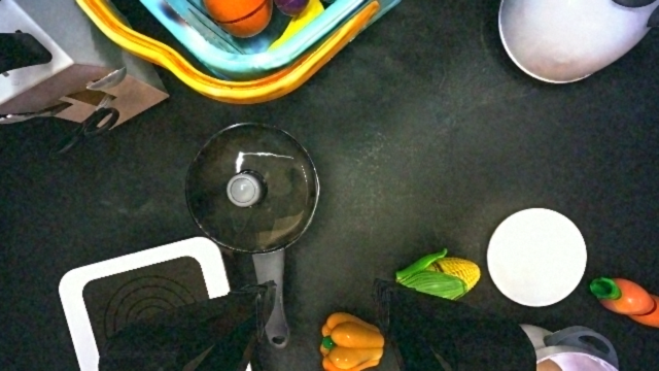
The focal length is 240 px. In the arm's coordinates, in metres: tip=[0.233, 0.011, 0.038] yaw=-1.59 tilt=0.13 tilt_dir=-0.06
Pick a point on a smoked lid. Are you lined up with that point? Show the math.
Smoked lid: pixel (254, 194)
Spot straight below the gripper: (326, 236)
Offset right in the picture: about -0.057 m
Offset up in the picture: about 0.048 m
Picture right, in the arm's axes = (cos(yaw), sin(yaw)) = (cos(-1.59), sin(-1.59)) = (-0.019, -1.000)
Picture up, in the arm's axes = (-sin(yaw), cos(yaw)) = (1.000, -0.019)
Move = offset right * picture right + offset up * picture up = -0.057 * (-0.019, -1.000) + 0.048 * (1.000, -0.019) = (0.049, 0.056) m
Target = tip + move = (0.233, 0.011) + (0.049, 0.056) = (0.282, 0.067) m
Length of the move = sqrt(0.049^2 + 0.056^2) = 0.074 m
Lined up (within 0.02 m)? 0.074 >= 0.02, so no
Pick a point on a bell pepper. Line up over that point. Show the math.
Bell pepper: pixel (349, 340)
Spot straight below the gripper: (326, 236)
Offset right in the picture: about 0.022 m
Offset up in the picture: about -0.084 m
Picture right, in the arm's axes = (cos(yaw), sin(yaw)) = (cos(-1.59), sin(-1.59)) = (-0.019, -1.000)
Picture up, in the arm's axes = (-sin(yaw), cos(yaw)) = (1.000, -0.019)
Move = offset right * picture right + offset up * picture up = 0.022 * (-0.019, -1.000) + (-0.084) * (1.000, -0.019) = (-0.084, -0.020) m
Target = tip + move = (0.233, 0.011) + (-0.084, -0.020) = (0.149, -0.009) m
Length of the move = sqrt((-0.084)^2 + (-0.020)^2) = 0.086 m
Lined up before moving (within 0.02 m)? 0.086 >= 0.02, so no
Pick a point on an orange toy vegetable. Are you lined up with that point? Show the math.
Orange toy vegetable: pixel (638, 303)
Spot straight below the gripper: (326, 236)
Offset right in the picture: about 0.292 m
Offset up in the picture: about -0.055 m
Picture right, in the arm's axes = (cos(yaw), sin(yaw)) = (cos(-1.59), sin(-1.59)) = (-0.019, -1.000)
Picture up, in the arm's axes = (-sin(yaw), cos(yaw)) = (1.000, -0.019)
Move = offset right * picture right + offset up * picture up = 0.292 * (-0.019, -1.000) + (-0.055) * (1.000, -0.019) = (-0.061, -0.291) m
Target = tip + move = (0.233, 0.011) + (-0.061, -0.291) = (0.172, -0.280) m
Length of the move = sqrt((-0.061)^2 + (-0.291)^2) = 0.297 m
Lined up (within 0.02 m)? 0.297 >= 0.02, so no
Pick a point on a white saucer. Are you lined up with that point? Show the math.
White saucer: pixel (528, 241)
Spot straight below the gripper: (326, 236)
Offset right in the picture: about 0.213 m
Offset up in the picture: about -0.005 m
Picture right, in the arm's axes = (cos(yaw), sin(yaw)) = (cos(-1.59), sin(-1.59)) = (-0.019, -1.000)
Picture up, in the arm's axes = (-sin(yaw), cos(yaw)) = (1.000, -0.019)
Move = offset right * picture right + offset up * picture up = 0.213 * (-0.019, -1.000) + (-0.005) * (1.000, -0.019) = (-0.009, -0.213) m
Target = tip + move = (0.233, 0.011) + (-0.009, -0.213) = (0.224, -0.202) m
Length of the move = sqrt((-0.009)^2 + (-0.213)^2) = 0.213 m
Lined up (within 0.02 m)? 0.213 >= 0.02, so no
